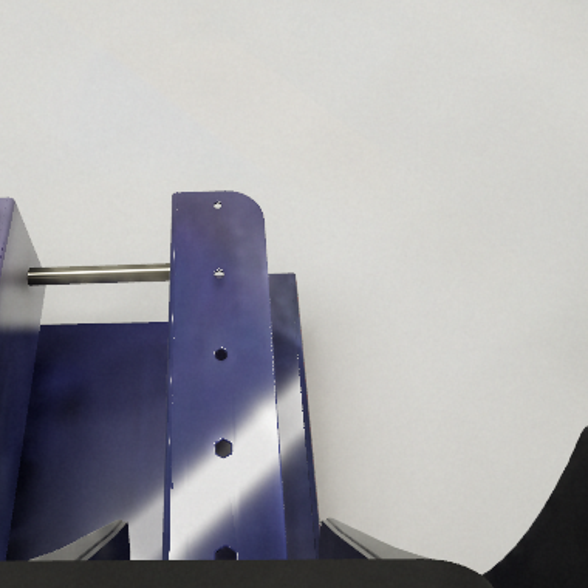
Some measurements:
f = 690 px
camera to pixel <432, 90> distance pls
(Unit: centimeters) That's 31.8 centimeters.
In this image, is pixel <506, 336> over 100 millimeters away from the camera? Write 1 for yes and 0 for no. 1
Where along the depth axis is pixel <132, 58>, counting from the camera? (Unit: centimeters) 32.2 centimeters, roughly.
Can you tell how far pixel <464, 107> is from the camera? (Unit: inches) It's roughly 12.3 inches from the lens.
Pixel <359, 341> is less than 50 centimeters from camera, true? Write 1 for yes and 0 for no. 1
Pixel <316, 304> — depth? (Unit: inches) Estimated at 10.5 inches.
